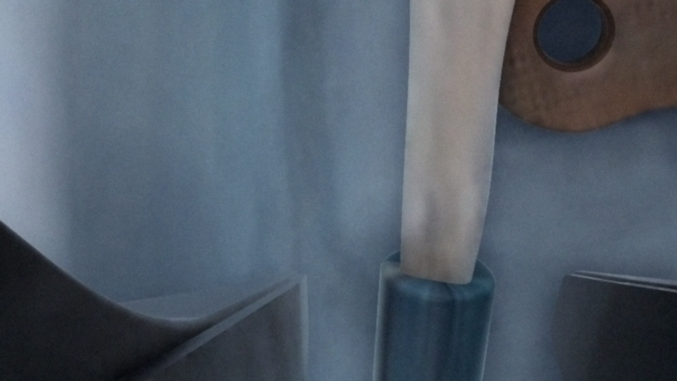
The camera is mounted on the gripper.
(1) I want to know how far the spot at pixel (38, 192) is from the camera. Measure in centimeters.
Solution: 6.4 cm.
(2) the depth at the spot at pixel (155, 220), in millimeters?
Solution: 81 mm.
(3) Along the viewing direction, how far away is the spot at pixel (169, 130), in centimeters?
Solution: 8.0 cm.
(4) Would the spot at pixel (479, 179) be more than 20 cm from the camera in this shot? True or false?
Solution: False.
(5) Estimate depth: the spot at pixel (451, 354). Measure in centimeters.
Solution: 9.8 cm.
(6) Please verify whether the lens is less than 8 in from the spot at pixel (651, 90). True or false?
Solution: True.
